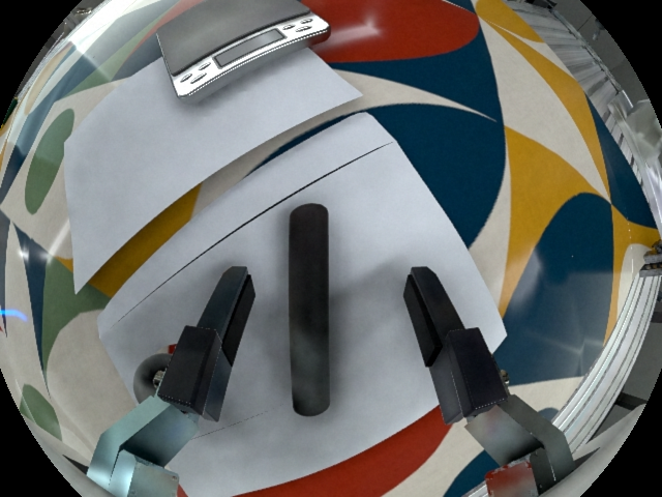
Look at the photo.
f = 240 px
| less depth (the spot at pixel (211,12) vs the dark bar near (304,295)) | The dark bar near (304,295) |
| point-to-point distance the dark bar near (304,295)–the silver pocket scale near (220,55) | 14.6 centimeters |
| depth of the silver pocket scale near (220,55) | 10.3 centimeters |
| more distant: the spot at pixel (350,275) or the spot at pixel (181,345) | The spot at pixel (350,275) |
| 3D distance between the spot at pixel (444,97) and the spot at pixel (181,345) | 17.5 centimeters |
| farther from viewpoint the spot at pixel (290,329) vs the spot at pixel (444,97) | The spot at pixel (444,97) |
| estimated 3D distance, the spot at pixel (550,227) to the spot at pixel (350,275) | 13.7 centimeters |
